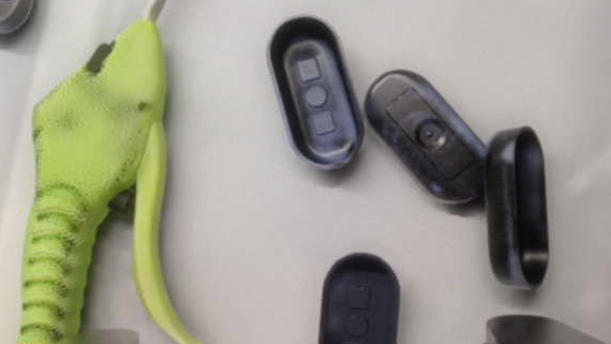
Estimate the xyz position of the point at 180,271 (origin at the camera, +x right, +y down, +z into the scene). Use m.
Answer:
(-0.048, 0.039, 0.215)

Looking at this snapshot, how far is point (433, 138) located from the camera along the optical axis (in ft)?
0.65

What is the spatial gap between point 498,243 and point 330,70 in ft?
0.29

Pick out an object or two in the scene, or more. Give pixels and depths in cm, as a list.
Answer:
- green air blow gun (92, 144): 19.5 cm

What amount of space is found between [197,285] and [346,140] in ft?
0.26

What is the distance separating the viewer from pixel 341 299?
20.8cm

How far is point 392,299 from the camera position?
203 millimetres

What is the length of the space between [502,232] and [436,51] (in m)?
0.07

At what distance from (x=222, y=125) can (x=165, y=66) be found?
32mm

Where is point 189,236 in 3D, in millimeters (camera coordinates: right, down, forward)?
(-45, 25, 215)

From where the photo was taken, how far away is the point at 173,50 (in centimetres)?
21.9

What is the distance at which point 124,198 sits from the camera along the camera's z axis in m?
0.20

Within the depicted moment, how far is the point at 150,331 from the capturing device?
214mm

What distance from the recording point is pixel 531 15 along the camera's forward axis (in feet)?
0.69

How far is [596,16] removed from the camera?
210mm
